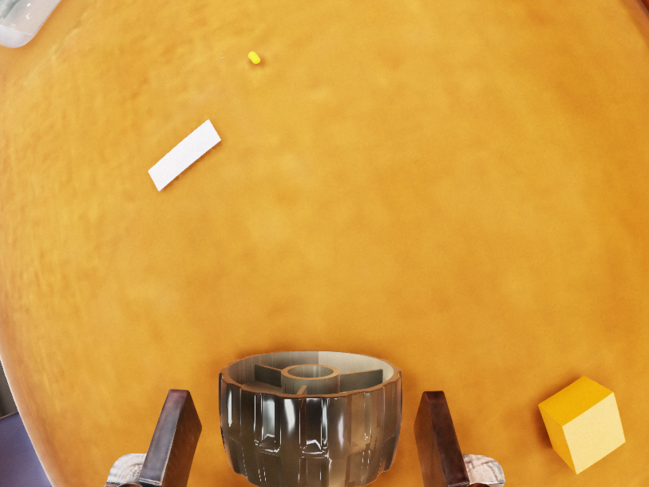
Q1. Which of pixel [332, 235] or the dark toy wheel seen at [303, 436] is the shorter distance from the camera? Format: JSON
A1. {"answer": "dark toy wheel seen at [303, 436]"}

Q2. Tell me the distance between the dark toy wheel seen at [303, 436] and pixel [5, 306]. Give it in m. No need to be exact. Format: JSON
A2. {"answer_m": 0.23}

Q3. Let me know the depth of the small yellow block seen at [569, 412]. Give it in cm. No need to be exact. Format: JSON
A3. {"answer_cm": 11}

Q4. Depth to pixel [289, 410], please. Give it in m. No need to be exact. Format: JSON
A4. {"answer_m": 0.09}

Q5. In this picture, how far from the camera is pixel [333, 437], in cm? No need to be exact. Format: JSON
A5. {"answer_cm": 9}

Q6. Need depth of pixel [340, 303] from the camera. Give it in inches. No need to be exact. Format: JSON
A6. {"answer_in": 6}

